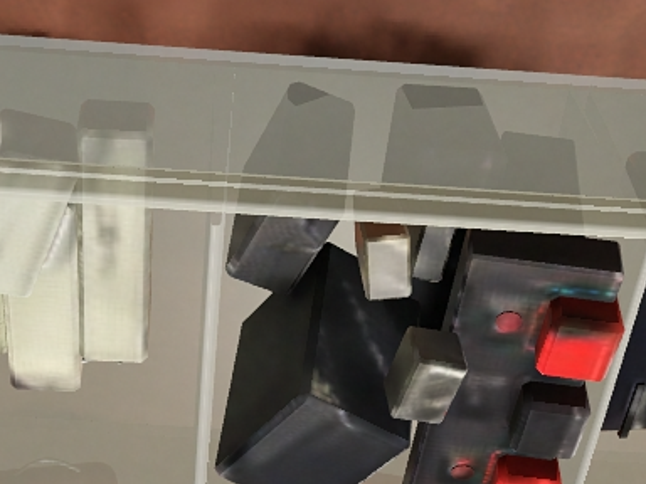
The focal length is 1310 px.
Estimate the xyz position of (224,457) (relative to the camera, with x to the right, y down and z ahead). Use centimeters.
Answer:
(-1.2, 2.6, 15.7)

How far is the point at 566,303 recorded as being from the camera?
0.145 metres

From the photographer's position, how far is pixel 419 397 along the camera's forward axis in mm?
143

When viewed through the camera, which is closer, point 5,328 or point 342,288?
point 342,288

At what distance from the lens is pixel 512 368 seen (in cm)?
15.4

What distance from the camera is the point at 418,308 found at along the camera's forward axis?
164 mm

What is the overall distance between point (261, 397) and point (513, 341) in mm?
30

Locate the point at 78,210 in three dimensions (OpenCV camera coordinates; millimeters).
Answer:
(-31, -4, 168)

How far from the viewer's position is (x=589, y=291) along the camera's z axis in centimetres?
14.5

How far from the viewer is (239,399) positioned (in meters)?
0.162

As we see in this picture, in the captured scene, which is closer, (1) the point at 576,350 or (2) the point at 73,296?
(1) the point at 576,350

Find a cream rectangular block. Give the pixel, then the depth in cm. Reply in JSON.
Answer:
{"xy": [105, 320], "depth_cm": 17.7}

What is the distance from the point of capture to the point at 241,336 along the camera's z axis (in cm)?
17.2

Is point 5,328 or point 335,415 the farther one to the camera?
point 5,328

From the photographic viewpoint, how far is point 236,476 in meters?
0.158

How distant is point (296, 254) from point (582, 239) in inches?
1.31
